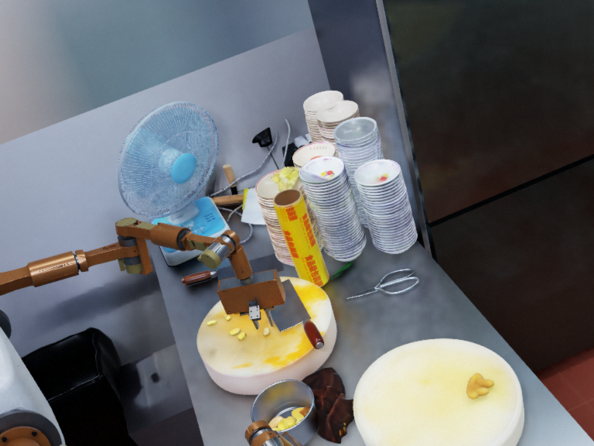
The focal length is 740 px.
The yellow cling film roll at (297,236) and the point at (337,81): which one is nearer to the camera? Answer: yellow cling film roll at (297,236)
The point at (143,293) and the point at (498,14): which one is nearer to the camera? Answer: point at (498,14)
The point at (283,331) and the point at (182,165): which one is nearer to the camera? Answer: point at (283,331)
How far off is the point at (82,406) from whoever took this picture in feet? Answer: 8.6
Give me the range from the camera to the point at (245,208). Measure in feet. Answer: 8.4
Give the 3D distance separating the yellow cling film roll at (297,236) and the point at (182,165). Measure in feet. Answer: 1.5
